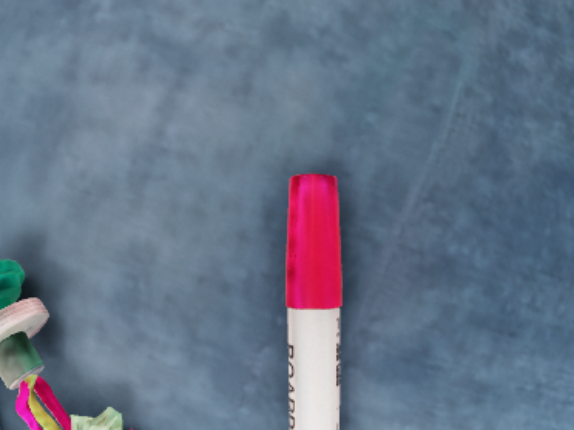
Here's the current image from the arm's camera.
Measured in 3D, the distance from pixel <332, 293> to pixel <14, 298> is 4.3 inches.
The camera is separated from pixel <14, 298> by 6.1 inches.
As far as I can tell, pixel <332, 293> is 5.6 inches from the camera.
Seen from the camera, pixel <334, 296> lies at a depth of 5.6 inches.
From where the picture was taken, pixel <306, 407> is about 5.4 inches away.
From where the picture was taken, pixel <19, 342> is about 5.6 inches away.
